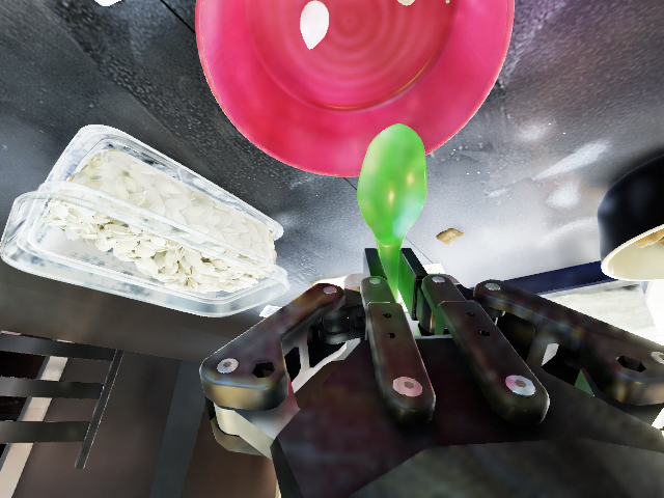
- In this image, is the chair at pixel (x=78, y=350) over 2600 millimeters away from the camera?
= No.
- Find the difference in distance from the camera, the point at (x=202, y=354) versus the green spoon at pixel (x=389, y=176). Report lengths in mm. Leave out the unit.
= 746
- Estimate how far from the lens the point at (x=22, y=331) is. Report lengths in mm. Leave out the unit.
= 700
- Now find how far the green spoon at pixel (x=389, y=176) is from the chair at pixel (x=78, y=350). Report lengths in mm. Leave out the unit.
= 1460
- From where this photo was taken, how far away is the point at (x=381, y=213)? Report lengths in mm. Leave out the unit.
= 162
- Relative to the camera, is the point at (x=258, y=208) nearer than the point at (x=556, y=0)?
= No.
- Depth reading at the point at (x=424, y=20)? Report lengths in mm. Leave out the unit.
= 150
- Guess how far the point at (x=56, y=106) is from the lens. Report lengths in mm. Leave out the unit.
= 197
